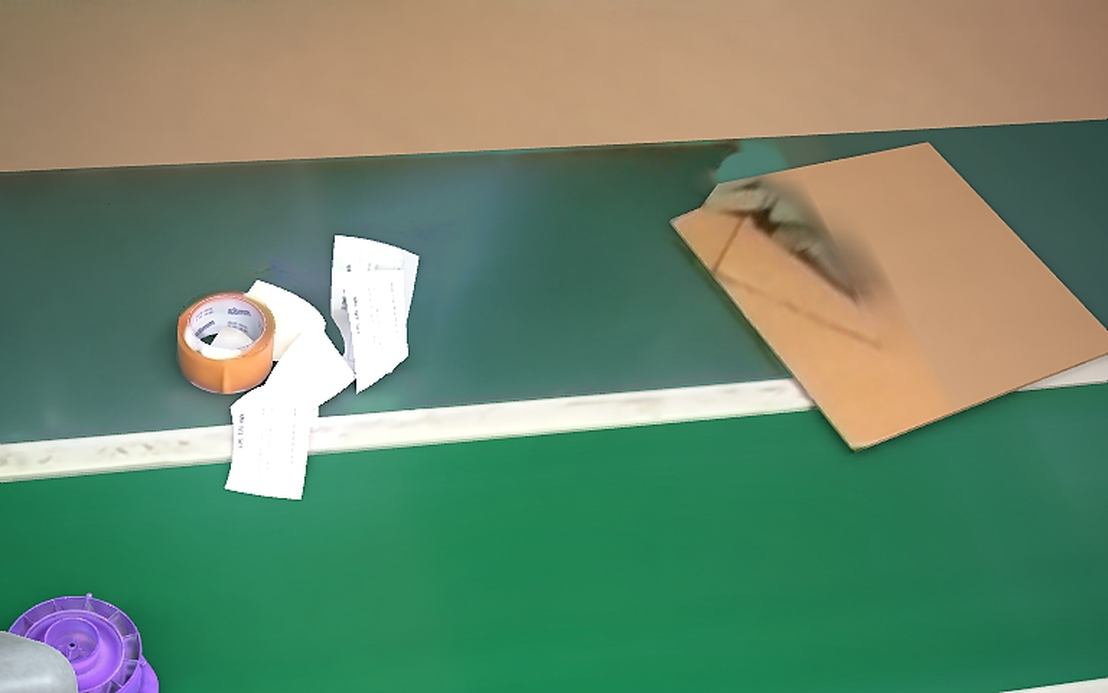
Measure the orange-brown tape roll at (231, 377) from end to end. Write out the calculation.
Actual size: about 11.5 cm
Edge pixels: (223, 393), (227, 290)
Size in the image = sqrt((227 - 223)^2 + (393 - 290)^2) = 103 px
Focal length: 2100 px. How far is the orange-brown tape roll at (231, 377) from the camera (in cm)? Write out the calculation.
Distance = focal length * actual size / size in the image = 2100 * 11.5 / 103 = 234.5 cm
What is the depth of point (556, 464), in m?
2.258
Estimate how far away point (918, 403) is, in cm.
239.2
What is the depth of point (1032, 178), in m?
2.721
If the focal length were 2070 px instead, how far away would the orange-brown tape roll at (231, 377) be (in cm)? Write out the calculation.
Distance = focal length * actual size / size in the image = 2070 * 11.5 / 103 = 231.1 cm
